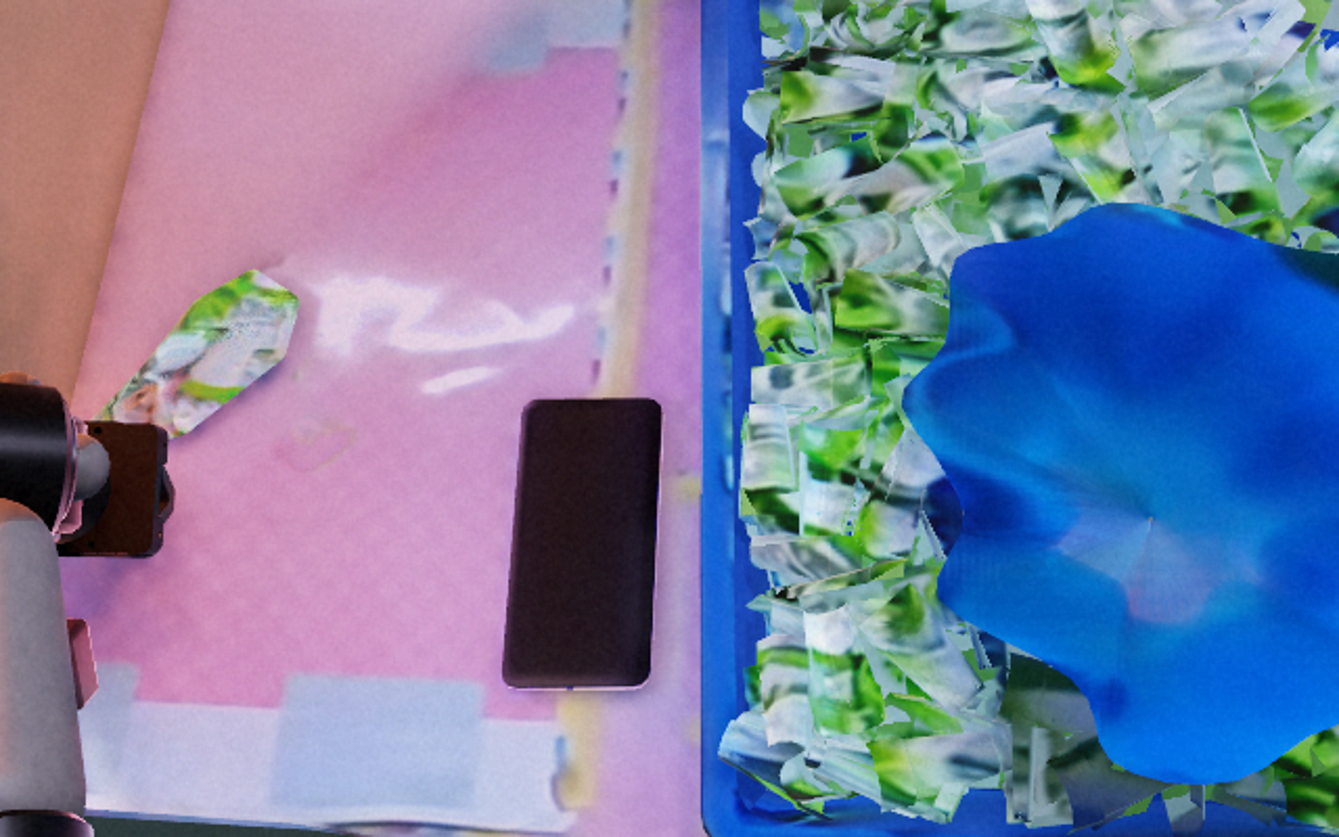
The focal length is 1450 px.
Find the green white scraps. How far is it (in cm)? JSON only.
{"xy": [1070, 30], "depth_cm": 73.6}
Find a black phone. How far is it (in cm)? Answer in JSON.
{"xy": [601, 603], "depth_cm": 78.4}
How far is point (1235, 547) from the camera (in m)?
0.66
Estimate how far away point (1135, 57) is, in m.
0.72
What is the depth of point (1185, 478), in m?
0.68
